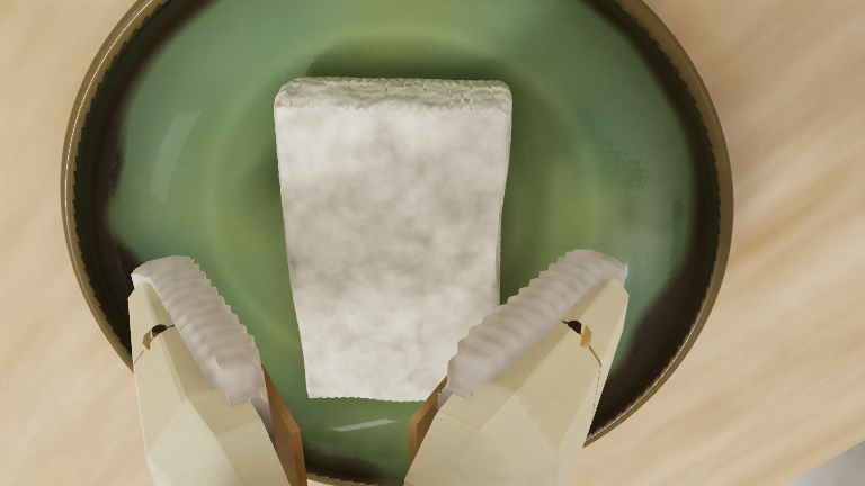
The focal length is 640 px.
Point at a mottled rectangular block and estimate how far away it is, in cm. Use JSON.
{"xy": [364, 146], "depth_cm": 17.6}
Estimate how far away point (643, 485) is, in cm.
31.2
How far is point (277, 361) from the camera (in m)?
0.25
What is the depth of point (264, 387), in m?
0.12
